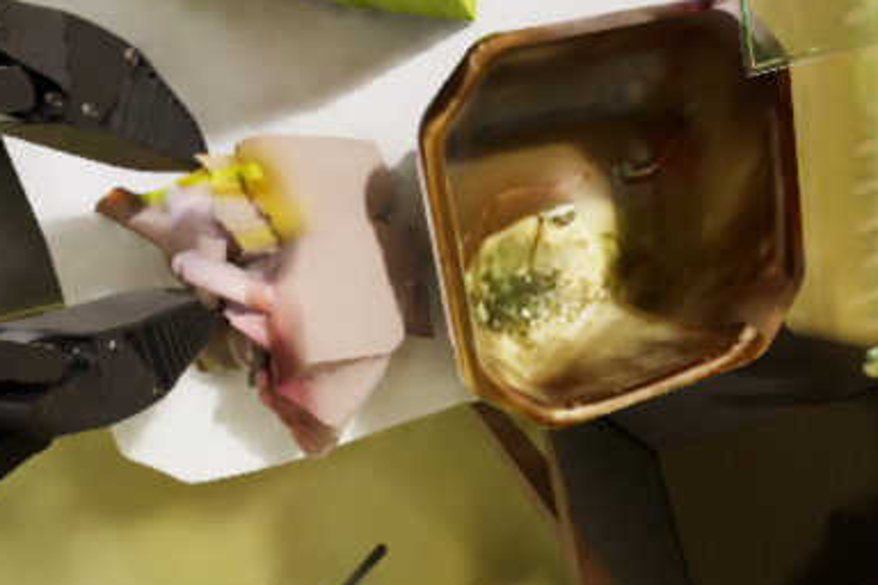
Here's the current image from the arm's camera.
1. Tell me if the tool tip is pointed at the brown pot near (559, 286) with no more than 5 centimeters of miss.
No
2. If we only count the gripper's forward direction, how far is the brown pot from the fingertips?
~6 centimeters
